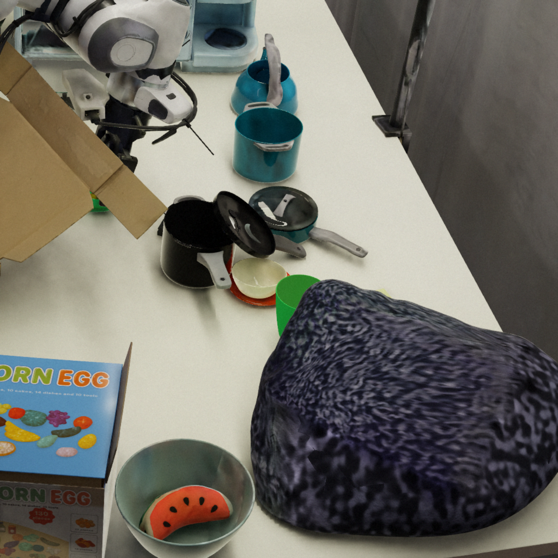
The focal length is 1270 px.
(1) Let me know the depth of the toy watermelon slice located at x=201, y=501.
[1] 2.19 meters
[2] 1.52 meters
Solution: 2
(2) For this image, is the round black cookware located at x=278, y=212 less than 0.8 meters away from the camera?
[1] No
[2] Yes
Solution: 1
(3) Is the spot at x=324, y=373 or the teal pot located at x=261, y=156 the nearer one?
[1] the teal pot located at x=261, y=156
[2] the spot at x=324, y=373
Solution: 2
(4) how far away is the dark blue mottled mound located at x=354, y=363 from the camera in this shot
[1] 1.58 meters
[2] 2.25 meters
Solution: 1
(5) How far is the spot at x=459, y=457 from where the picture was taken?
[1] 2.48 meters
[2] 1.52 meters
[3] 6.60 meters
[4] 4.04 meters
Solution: 2
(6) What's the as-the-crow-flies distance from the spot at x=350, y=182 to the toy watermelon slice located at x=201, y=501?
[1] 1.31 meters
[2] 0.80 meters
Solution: 2
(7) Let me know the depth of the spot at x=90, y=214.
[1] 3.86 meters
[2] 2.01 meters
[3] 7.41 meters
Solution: 2
